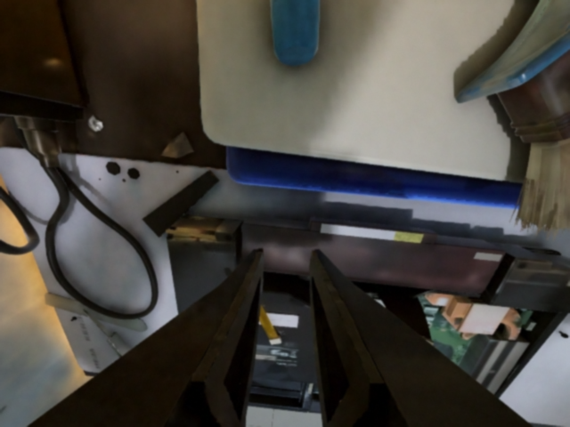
Query: How far apart, point to point, are the surface at <450, 167> and the black strip at <177, 206>?
Result: Approx. 19.3 centimetres.
Query: Does the blue black screwdriver at <302, 22> appear closer to the camera than the surface at <305, 211> in this picture? (yes/no)
Result: Yes.
Query: How far into the scene is the black strip at <177, 206>, counting from the camera?
Result: Approx. 16.3 centimetres.
Query: Need depth of the surface at <450, 167> from the camera.
Result: Approx. 9.3 centimetres.
Query: Okay, the surface at <139, 229> versus the surface at <313, 189>: which one's closer to the camera?
Result: The surface at <313, 189>.
Query: What's the depth of the surface at <224, 350> in this frame?
Result: Approx. 4.1 centimetres.
